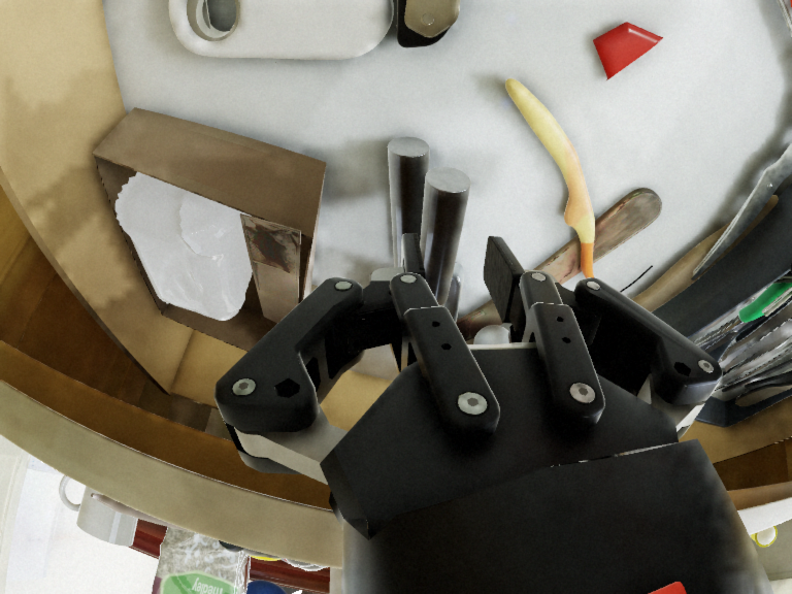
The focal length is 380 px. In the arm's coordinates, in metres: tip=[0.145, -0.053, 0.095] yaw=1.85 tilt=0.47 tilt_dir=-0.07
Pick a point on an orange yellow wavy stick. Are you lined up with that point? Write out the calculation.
Orange yellow wavy stick: at (538, 119)
Spot straight below the gripper: (453, 217)
Gap right in the image ≈ 0.033 m
Gap up in the image ≈ 0.044 m
Image right, in the arm's axes = (cos(yaw), sin(yaw)) = (cos(1.85), sin(1.85)) = (-0.276, 0.961)
Image up, in the arm's axes = (-sin(yaw), cos(yaw)) = (-0.961, -0.276)
Move = gap right × image right + gap up × image up = 0.033 × (-0.276, 0.961) + 0.044 × (-0.961, -0.276) = (-0.051, 0.020) m
Goal = tip + move = (0.145, -0.053) + (-0.051, 0.020) = (0.094, -0.033) m
Distance to move = √((-0.051)² + 0.020²) = 0.055 m
Lined up (within 0.02 m)? 0.055 ≥ 0.02, so no
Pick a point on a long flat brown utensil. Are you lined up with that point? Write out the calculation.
Long flat brown utensil: at (642, 203)
Spot straight below the gripper: (453, 217)
Gap right in the image ≈ 0.112 m
Gap up in the image ≈ 0.005 m
Image right, in the arm's axes = (cos(yaw), sin(yaw)) = (cos(1.85), sin(1.85)) = (-0.276, 0.961)
Image up, in the arm's axes = (-sin(yaw), cos(yaw)) = (-0.961, -0.276)
Move = gap right × image right + gap up × image up = 0.112 × (-0.276, 0.961) + 0.005 × (-0.961, -0.276) = (-0.036, 0.106) m
Goal = tip + move = (0.145, -0.053) + (-0.036, 0.106) = (0.109, 0.053) m
Distance to move = √((-0.036)² + 0.106²) = 0.112 m
Lined up (within 0.02 m)? 0.112 ≥ 0.02, so no
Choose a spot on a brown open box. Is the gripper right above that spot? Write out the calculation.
Brown open box: at (240, 166)
Spot straight below the gripper: (453, 217)
Gap right in the image ≈ -0.116 m
Gap up in the image ≈ 0.007 m
Image right, in the arm's axes = (cos(yaw), sin(yaw)) = (cos(1.85), sin(1.85)) = (-0.276, 0.961)
Image up, in the arm's axes = (-sin(yaw), cos(yaw)) = (-0.961, -0.276)
Move = gap right × image right + gap up × image up = -0.116 × (-0.276, 0.961) + 0.007 × (-0.961, -0.276) = (0.025, -0.113) m
Goal = tip + move = (0.145, -0.053) + (0.025, -0.113) = (0.170, -0.166) m
Distance to move = √(0.025² + (-0.113)²) = 0.116 m
Lined up (within 0.02 m)? 0.116 ≥ 0.02, so no
